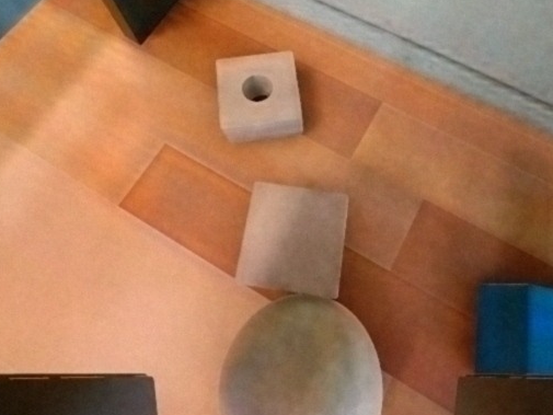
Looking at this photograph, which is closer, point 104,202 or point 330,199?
point 330,199

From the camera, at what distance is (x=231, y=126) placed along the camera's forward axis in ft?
0.403

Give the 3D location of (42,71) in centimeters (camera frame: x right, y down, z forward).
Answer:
(-10.0, -6.0, 15.3)

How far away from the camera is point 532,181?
12.4cm

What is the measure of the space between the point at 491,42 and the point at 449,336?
0.330 ft

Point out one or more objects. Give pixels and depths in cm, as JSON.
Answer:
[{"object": "square block", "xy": [284, 120], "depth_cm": 12.2}, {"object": "pale wooden egg", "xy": [332, 388], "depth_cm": 7.9}, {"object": "wooden cube", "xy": [283, 234], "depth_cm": 9.8}]

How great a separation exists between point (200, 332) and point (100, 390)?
69mm

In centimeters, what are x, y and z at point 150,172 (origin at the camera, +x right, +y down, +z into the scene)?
(-4.8, -1.5, 13.9)

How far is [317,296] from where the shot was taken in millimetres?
95

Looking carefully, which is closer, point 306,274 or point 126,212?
point 306,274

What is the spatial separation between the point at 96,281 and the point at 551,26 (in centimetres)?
16.9

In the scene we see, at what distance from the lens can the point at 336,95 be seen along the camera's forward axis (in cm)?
13.8

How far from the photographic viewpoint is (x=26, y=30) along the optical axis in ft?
0.519

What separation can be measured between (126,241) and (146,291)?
2.0cm

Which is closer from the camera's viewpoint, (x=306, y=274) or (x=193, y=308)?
(x=306, y=274)

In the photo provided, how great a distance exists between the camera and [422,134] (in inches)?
5.19

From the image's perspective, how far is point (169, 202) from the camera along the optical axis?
0.136 metres

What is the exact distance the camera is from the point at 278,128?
0.128 meters
